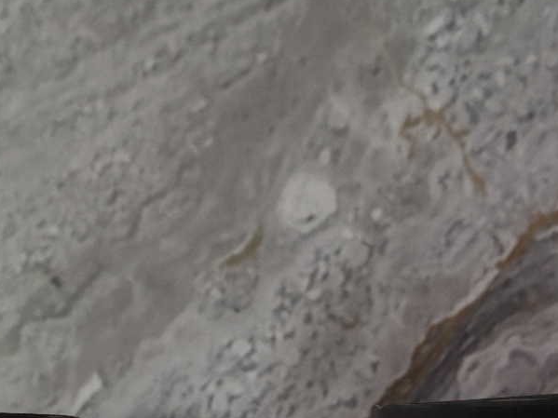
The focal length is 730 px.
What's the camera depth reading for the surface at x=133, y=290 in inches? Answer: 5.1
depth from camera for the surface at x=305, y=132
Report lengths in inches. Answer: 5.0
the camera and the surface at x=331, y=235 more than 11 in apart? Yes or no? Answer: no
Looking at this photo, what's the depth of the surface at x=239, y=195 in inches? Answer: 5.1
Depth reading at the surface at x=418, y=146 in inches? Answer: 5.1
